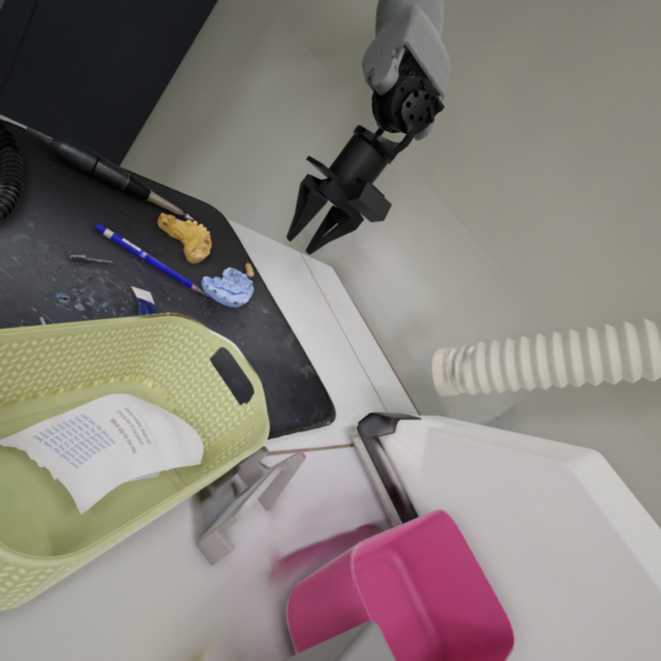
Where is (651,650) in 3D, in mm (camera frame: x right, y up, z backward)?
(248, -247, -316)

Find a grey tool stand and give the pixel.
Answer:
(213, 548)

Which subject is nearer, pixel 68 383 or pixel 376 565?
pixel 68 383

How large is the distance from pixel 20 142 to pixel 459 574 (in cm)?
61.8

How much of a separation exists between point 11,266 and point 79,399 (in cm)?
12.9

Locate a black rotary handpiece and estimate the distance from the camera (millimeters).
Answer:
(84, 163), 452 millimeters

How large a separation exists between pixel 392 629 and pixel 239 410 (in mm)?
242

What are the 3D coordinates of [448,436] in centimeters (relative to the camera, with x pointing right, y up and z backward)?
(12.8, -11.4, -44.3)

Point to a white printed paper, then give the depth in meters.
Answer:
[94,459], 0.245 meters

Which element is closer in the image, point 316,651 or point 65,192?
point 316,651

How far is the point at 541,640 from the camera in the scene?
36.0 cm

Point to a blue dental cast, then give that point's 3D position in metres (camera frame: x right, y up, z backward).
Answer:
(231, 289), at (-0.119, 0.049, -0.491)

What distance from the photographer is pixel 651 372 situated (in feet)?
1.349

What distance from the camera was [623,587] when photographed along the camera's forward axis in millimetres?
332

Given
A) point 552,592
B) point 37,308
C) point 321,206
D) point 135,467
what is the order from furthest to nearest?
1. point 321,206
2. point 552,592
3. point 37,308
4. point 135,467

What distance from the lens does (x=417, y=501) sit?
0.451 metres

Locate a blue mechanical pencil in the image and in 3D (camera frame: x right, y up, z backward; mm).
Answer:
(144, 255), at (-200, 81, -440)

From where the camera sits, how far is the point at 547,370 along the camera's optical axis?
46.3 centimetres

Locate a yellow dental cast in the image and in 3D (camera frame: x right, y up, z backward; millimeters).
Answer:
(188, 233), at (-183, 124, -527)

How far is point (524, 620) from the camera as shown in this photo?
0.370 meters

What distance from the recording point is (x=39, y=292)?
1.075 ft

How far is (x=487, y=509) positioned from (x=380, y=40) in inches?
23.33

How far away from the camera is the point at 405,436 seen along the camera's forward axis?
1.551 ft
